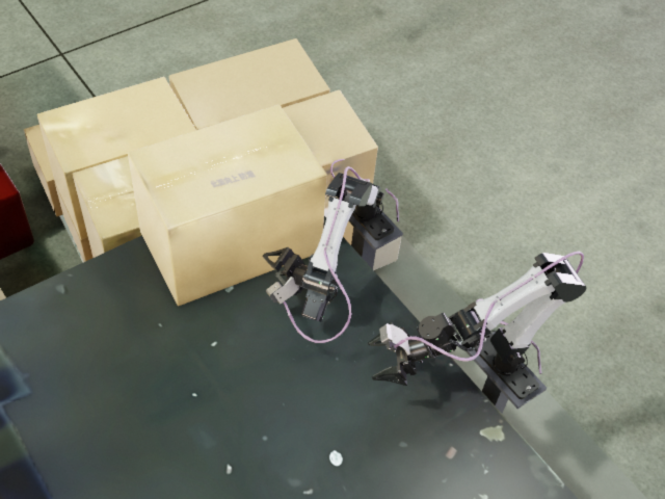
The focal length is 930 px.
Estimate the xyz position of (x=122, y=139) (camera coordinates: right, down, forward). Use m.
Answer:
(-0.678, -0.353, 2.991)

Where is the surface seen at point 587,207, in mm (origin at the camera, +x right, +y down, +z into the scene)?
(1057, -174, 3848)

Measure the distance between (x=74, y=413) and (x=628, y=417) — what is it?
6.334ft

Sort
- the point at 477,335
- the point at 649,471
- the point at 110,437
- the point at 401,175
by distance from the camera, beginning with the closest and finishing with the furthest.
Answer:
1. the point at 477,335
2. the point at 110,437
3. the point at 649,471
4. the point at 401,175

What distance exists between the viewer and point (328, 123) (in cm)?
310.7

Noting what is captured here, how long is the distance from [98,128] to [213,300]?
2.701 feet

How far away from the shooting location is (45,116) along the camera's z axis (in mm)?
3034

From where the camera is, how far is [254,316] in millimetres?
2541

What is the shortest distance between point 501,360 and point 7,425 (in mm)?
1243

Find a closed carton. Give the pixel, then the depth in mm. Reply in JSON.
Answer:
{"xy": [248, 173], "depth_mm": 2415}

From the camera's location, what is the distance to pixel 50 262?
11.540 feet

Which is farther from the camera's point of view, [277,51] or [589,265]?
[589,265]

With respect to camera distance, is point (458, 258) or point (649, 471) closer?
point (649, 471)

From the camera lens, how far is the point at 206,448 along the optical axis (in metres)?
2.295

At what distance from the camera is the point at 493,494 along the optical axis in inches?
89.22

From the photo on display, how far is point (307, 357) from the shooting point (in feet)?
8.111

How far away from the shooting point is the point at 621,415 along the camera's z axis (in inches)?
128.38

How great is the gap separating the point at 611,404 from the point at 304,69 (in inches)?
63.09
